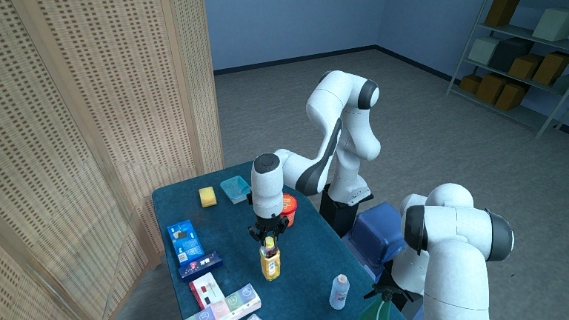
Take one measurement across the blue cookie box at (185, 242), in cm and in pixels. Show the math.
Real span ~ 9.6 cm
Endpoints: (174, 246), (197, 238)
Span in the image = sqrt((197 - 174)**2 + (246 - 238)**2) = 24 px
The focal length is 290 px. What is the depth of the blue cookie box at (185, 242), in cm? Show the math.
Distance from the camera = focal length * real span / span in the image = 290 * 9.6 / 24 = 116.0 cm
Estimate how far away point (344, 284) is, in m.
0.976
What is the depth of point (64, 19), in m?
1.038
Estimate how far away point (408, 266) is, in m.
1.080
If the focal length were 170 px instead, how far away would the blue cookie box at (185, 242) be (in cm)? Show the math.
Distance from the camera = focal length * real span / span in the image = 170 * 9.6 / 24 = 68.0 cm
